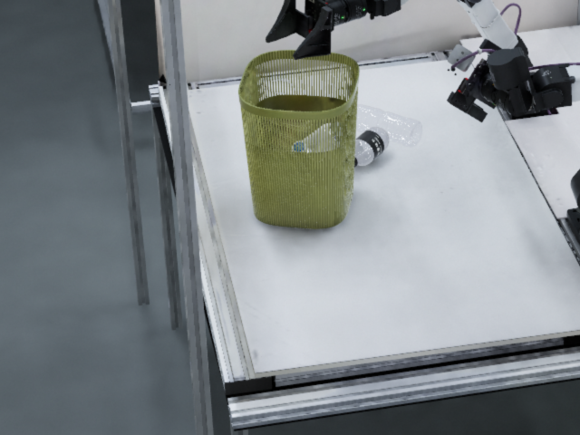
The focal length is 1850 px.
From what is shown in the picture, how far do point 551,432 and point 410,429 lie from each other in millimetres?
341

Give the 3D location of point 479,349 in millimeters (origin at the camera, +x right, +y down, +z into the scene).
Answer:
(366, 254, 3565)

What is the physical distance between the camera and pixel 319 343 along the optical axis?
3.560 meters

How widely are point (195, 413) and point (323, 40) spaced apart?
0.857m

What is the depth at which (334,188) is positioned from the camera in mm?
3831

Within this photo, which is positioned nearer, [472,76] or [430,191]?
[472,76]

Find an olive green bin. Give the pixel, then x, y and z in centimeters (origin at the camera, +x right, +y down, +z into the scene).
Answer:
[313, 183], at (4.8, -7.0, 381.2)

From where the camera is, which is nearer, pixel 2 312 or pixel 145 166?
pixel 2 312

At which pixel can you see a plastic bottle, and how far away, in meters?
(366, 154), 4.050 meters

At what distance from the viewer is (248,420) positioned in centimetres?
347.6

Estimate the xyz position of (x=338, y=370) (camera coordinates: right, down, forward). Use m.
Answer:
(0.093, 0.292, 3.539)

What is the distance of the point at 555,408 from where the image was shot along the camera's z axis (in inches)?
179.21

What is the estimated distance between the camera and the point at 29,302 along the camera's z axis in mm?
4999

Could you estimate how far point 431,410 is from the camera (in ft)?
14.971

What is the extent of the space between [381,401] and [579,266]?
533 mm

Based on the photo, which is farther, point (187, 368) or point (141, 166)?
point (141, 166)

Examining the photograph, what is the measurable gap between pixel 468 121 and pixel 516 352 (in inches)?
30.16

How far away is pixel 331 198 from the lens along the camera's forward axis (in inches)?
151.27

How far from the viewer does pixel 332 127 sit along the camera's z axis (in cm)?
373.1
